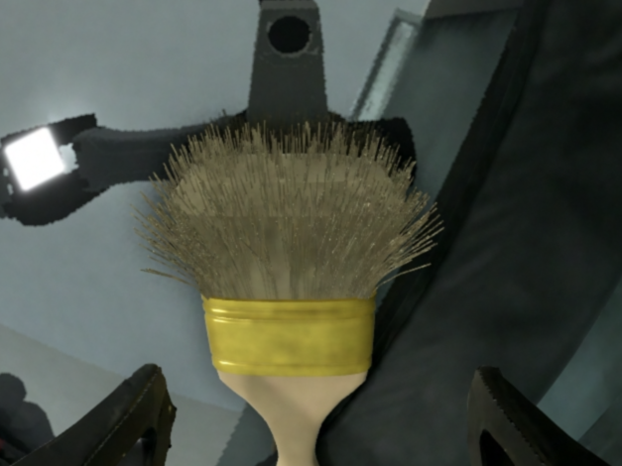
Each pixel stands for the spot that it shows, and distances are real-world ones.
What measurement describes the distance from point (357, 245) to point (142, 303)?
81 mm

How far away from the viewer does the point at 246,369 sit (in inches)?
5.16

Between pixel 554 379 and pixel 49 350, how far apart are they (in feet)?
0.636

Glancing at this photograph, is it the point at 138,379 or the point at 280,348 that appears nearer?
the point at 138,379

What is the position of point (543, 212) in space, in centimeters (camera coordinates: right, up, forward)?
(6.7, 0.4, 12.0)

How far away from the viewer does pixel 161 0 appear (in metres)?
0.102

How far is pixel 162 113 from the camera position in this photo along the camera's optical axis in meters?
0.115

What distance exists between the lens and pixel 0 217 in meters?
0.130

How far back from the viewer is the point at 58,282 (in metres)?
0.141

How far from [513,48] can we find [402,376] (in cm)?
10.8

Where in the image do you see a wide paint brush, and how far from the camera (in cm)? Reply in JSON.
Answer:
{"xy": [315, 295], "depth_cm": 12.0}

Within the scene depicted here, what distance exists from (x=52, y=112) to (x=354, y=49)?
0.089 metres

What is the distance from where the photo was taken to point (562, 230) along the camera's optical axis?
122mm

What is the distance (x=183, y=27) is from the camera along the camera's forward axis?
105mm

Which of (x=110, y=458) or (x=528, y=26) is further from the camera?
(x=528, y=26)

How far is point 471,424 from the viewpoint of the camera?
0.094 m

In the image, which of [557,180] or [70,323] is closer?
[557,180]

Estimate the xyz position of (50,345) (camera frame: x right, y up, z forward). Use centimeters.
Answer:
(-10.0, -4.7, 15.4)
